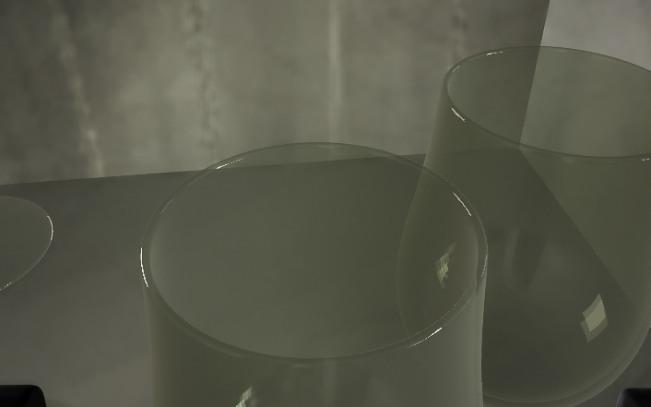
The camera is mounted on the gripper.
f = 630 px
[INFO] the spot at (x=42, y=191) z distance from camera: 33 cm.
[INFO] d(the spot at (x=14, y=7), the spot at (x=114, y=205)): 10 cm.
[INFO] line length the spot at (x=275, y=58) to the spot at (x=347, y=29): 4 cm.
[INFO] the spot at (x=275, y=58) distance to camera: 31 cm.
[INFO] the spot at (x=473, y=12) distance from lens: 31 cm.
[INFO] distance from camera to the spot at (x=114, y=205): 32 cm.
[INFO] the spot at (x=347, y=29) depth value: 31 cm.
